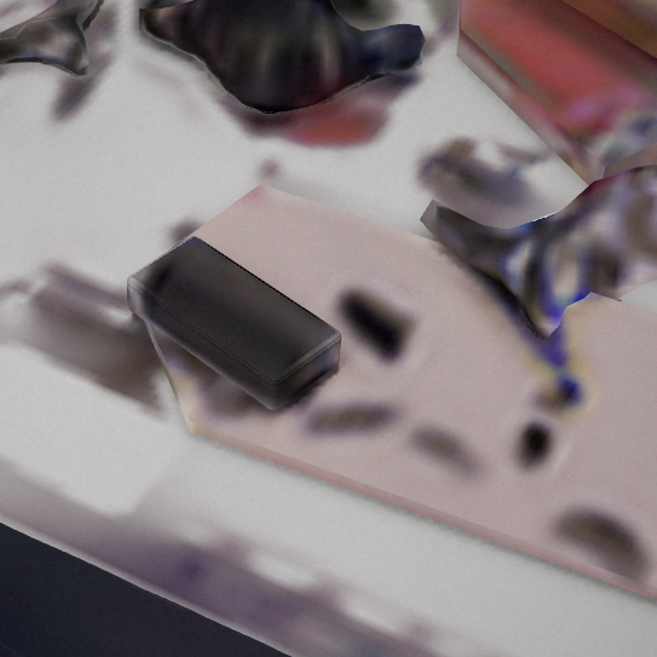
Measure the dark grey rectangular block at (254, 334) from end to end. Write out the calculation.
Physical size ≈ 11.7 cm
Endpoints: (151, 261), (317, 379)
Apparent size = √((317 − 151)² + (379 − 261)²) = 204 px
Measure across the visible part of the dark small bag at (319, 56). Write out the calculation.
Physical size ≈ 15.3 cm
Endpoints: (192, 56), (421, 56)
Apparent size = 421 − 192 = 229 px
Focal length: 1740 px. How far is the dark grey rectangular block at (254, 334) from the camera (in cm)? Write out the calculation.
Distance from the camera = focal length × physical size / apparent size = 1740 × 11.7 / 204 = 99.8 cm
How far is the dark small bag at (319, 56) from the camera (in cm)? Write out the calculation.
Distance from the camera = focal length × physical size / apparent size = 1740 × 15.3 / 229 = 116.3 cm
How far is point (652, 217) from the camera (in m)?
1.01
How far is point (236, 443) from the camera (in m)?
0.90
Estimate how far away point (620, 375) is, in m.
0.94
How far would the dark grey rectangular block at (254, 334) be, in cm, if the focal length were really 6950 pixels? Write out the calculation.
Distance from the camera = focal length × physical size / apparent size = 6950 × 11.7 / 204 = 398.6 cm
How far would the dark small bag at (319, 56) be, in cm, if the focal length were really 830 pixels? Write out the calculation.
Distance from the camera = focal length × physical size / apparent size = 830 × 15.3 / 229 = 55.5 cm
